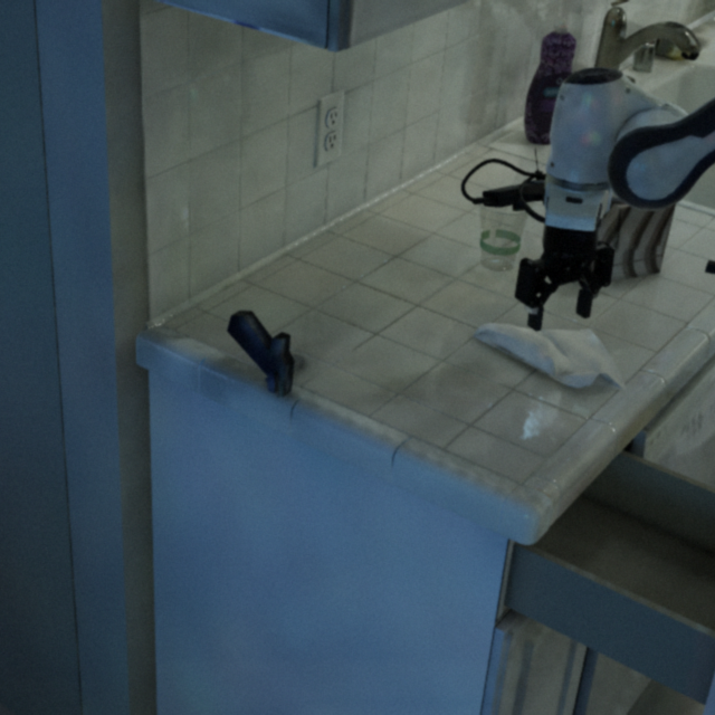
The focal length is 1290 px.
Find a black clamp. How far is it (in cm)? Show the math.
Position in the image: (274, 354)
Opposite edges: (242, 310), (292, 382)
Size in pixels = √((292 - 242)² + (382 - 310)²) = 88 px
Real size ≈ 11.3 cm
Depth = focal length × real size / size in pixels = 1290 × 11.3 / 88 = 165.6 cm
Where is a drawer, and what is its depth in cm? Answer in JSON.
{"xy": [666, 585], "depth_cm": 168.4}
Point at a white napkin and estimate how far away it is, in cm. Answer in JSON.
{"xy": [565, 348], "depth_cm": 182.6}
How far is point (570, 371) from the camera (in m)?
1.777
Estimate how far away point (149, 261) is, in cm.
176.9
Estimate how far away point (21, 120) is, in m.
1.702
